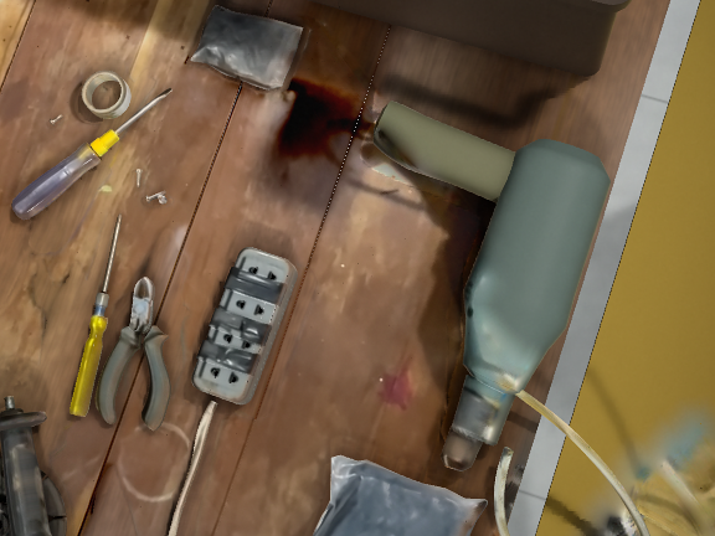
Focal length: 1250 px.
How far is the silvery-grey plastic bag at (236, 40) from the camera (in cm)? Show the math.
Actual span ≈ 8.6 cm
Edges: (203, 28), (291, 61)
Span in pixels = sqrt((291 - 203)^2 + (61 - 28)^2) = 94 px
Distance from the camera = focal length * actual span / span in pixels = 1250 * 8.6 / 94 = 114.4 cm
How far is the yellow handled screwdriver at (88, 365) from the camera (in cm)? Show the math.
Actual span ≈ 10.5 cm
Edges: (77, 415), (106, 294)
Span in pixels = sqrt((106 - 77)^2 + (415 - 294)^2) = 124 px
Distance from the camera = focal length * actual span / span in pixels = 1250 * 10.5 / 124 = 105.8 cm
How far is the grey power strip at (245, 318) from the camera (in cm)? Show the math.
Actual span ≈ 12.5 cm
Edges: (217, 396), (270, 254)
Span in pixels = sqrt((270 - 217)^2 + (396 - 254)^2) = 152 px
Distance from the camera = focal length * actual span / span in pixels = 1250 * 12.5 / 152 = 102.8 cm
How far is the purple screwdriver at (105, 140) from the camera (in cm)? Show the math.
Actual span ≈ 17.2 cm
Edges: (16, 214), (168, 88)
Span in pixels = sqrt((168 - 16)^2 + (214 - 88)^2) = 197 px
Distance from the camera = focal length * actual span / span in pixels = 1250 * 17.2 / 197 = 109.1 cm
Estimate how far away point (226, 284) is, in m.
1.04
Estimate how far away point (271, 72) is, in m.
1.09
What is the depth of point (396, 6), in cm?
104.2
